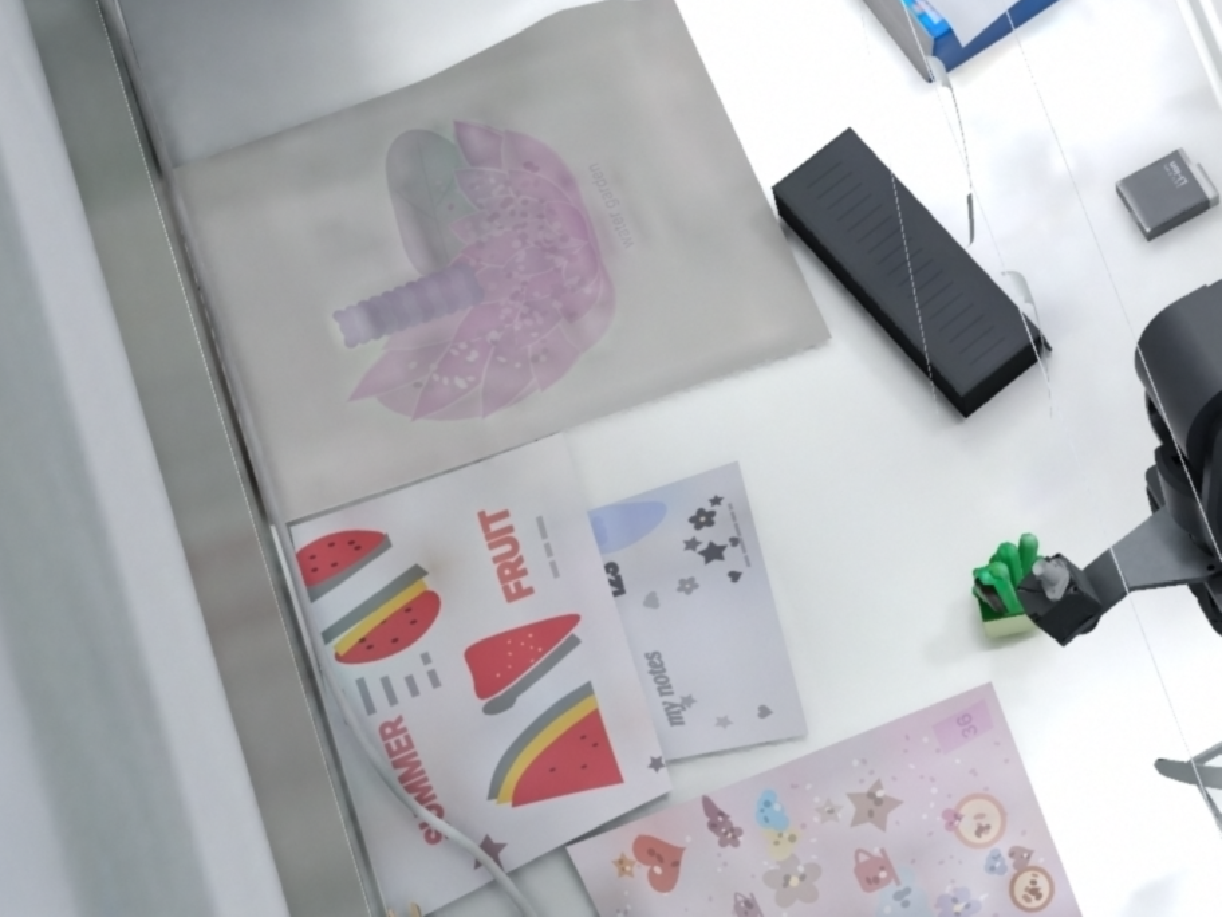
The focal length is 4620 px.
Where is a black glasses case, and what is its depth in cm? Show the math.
Location: (871, 244)
Endpoints: (806, 160), (1010, 383)
Size in pixels = sqrt((1010 - 806)^2 + (383 - 160)^2) = 302 px
Physical size ≈ 15.8 cm
Distance from the camera = focal length * physical size / size in pixels = 4620 * 15.8 / 302 = 241.7 cm
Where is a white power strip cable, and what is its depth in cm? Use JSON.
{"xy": [365, 743], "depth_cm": 232.6}
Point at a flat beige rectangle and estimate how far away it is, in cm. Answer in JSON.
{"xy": [409, 217], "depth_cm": 243.7}
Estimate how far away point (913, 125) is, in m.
2.416
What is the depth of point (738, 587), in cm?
233.4
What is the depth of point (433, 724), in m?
2.331
